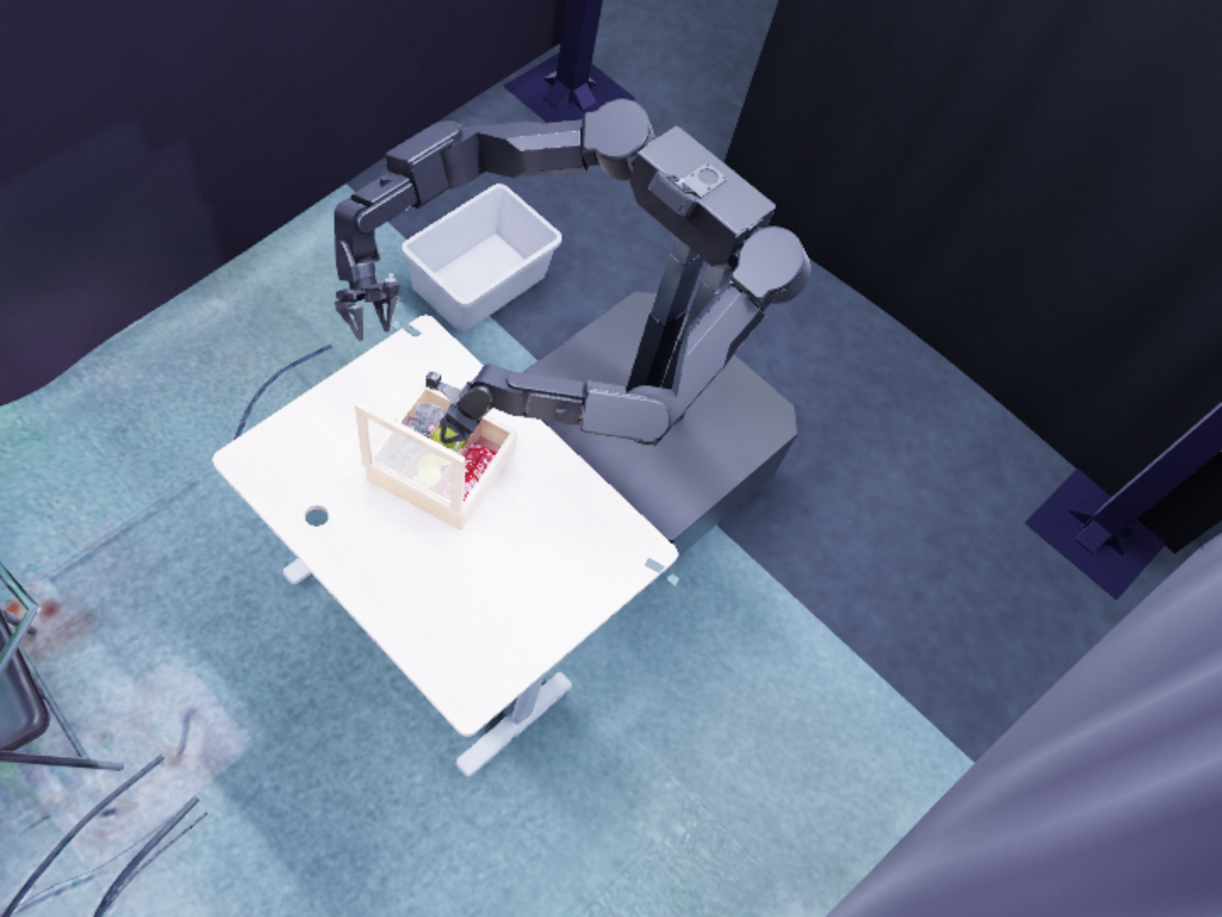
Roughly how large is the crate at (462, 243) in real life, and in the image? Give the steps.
Real size: about 42.1 cm
Edges: (420, 296), (539, 215)
Size in the image = sqrt((539 - 420)^2 + (296 - 215)^2) = 144 px
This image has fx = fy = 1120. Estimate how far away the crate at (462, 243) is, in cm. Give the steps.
Depth = focal length * real size / size in the image = 1120 * 42.1 / 144 = 327.4 cm
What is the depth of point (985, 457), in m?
3.271
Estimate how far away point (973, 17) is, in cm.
267.3
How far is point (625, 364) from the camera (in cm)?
297.3
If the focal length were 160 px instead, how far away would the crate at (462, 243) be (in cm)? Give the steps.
Depth = focal length * real size / size in the image = 160 * 42.1 / 144 = 46.8 cm
